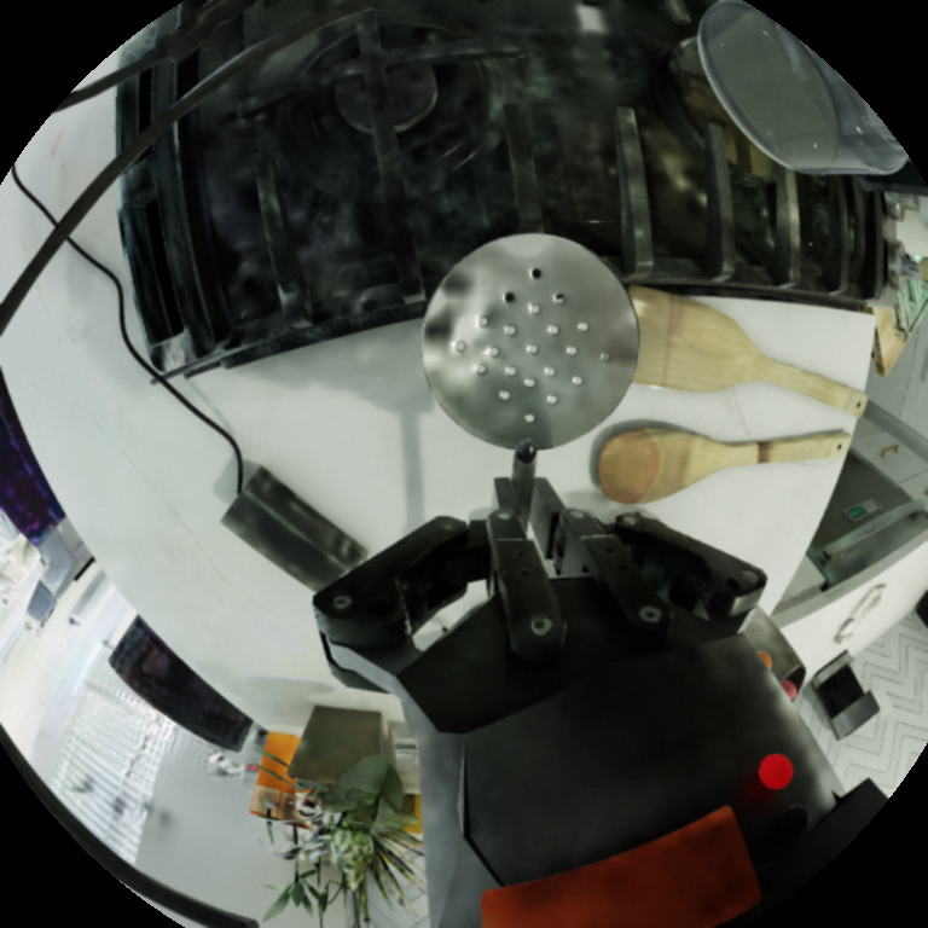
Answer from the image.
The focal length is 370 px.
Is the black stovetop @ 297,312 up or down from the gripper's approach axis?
up
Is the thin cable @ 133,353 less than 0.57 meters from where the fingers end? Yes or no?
Yes
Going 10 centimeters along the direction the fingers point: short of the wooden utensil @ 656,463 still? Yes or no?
No
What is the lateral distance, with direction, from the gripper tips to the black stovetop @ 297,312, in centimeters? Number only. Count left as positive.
10.9
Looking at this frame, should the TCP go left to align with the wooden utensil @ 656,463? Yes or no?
No
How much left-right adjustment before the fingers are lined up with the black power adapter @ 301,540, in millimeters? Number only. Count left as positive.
138
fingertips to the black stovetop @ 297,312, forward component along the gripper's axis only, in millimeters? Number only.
29
